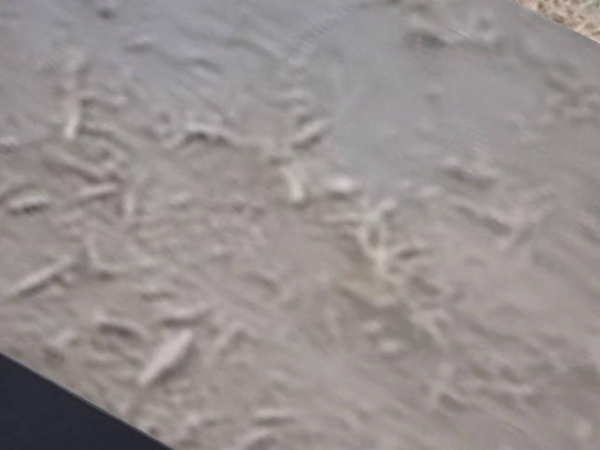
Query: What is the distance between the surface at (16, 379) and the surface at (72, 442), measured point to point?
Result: 1.0 cm
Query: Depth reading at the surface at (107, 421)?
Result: 9.4 cm
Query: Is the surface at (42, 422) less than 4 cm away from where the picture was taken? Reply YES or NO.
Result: NO
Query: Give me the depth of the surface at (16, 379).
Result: 9.5 cm
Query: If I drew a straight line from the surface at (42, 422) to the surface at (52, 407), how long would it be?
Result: 0.2 cm
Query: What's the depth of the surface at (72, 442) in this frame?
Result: 9.5 cm
